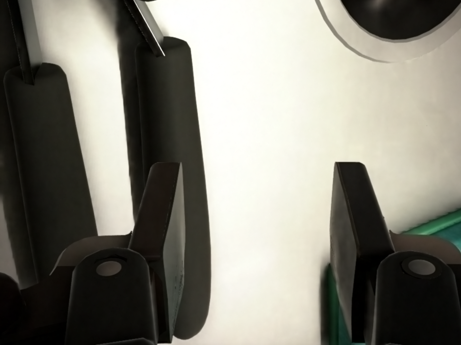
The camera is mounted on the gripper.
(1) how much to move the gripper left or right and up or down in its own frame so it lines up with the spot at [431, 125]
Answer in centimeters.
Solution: 8.0 centimeters to the right / 3.4 centimeters down
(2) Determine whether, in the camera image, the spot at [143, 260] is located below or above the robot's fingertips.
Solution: Below
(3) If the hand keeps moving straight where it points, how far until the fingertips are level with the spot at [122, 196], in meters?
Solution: 0.056 meters
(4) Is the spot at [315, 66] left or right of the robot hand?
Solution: Right
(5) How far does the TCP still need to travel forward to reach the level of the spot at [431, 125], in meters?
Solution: 0.121 meters
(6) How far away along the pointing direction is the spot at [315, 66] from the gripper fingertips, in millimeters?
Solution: 91 millimeters
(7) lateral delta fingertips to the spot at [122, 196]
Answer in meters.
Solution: 0.045 meters to the left
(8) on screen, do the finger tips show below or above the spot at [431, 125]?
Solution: Below
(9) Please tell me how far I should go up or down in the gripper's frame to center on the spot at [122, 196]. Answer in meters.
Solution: 0.032 meters down
